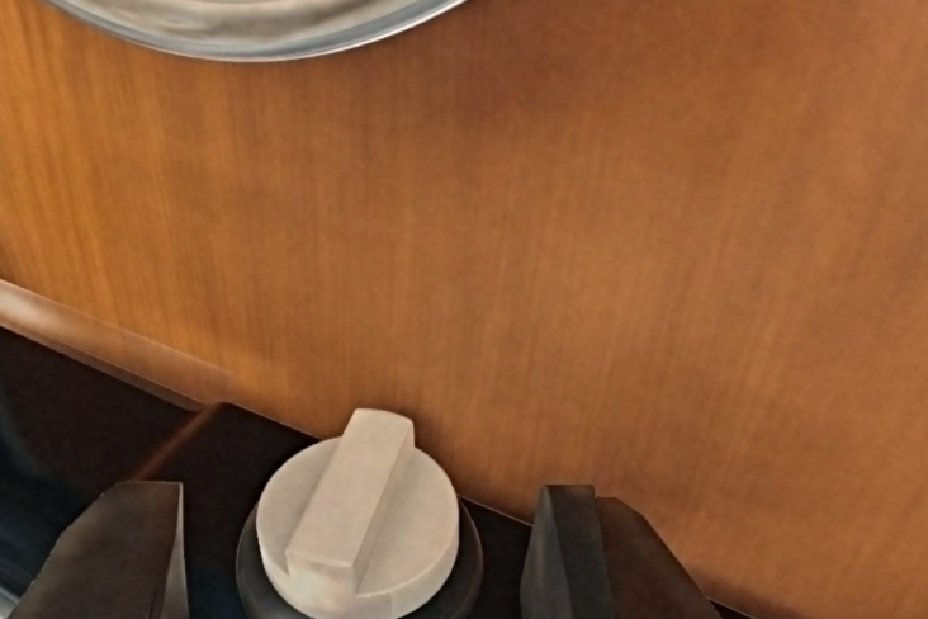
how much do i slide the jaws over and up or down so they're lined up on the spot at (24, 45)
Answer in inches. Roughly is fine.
2 in left and 2 in up should do it.

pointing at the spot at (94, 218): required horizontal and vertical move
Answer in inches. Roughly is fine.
2 in left and 1 in up should do it.

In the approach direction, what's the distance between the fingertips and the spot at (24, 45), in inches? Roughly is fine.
Roughly 2 in.

